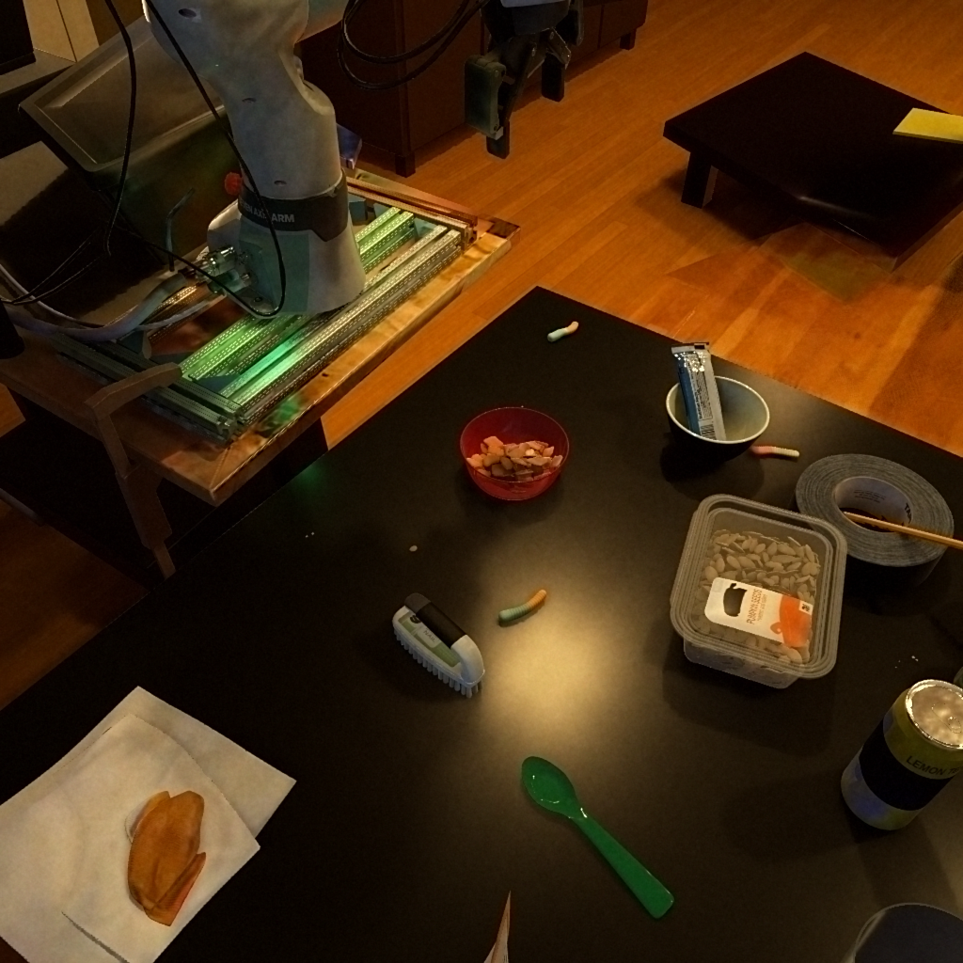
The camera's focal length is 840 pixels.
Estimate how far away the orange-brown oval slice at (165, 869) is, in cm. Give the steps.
True size ≈ 10.5 cm
Edge pixels: (163, 790), (168, 926)
Apparent size = √((168 − 163)² + (926 − 790)²) = 136 px
Distance = focal length × true size / apparent size = 840 × 10.5 / 136 = 64.9 cm
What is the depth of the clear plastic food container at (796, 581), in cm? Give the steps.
True size ≈ 14.7 cm
Edge pixels: (677, 571), (840, 614)
Apparent size = √((840 − 677)² + (614 − 571)²) = 169 px
Distance = focal length × true size / apparent size = 840 × 14.7 / 169 = 73.1 cm
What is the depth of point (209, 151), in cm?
111.6
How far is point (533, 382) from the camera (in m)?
1.07
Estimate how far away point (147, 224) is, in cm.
109.2
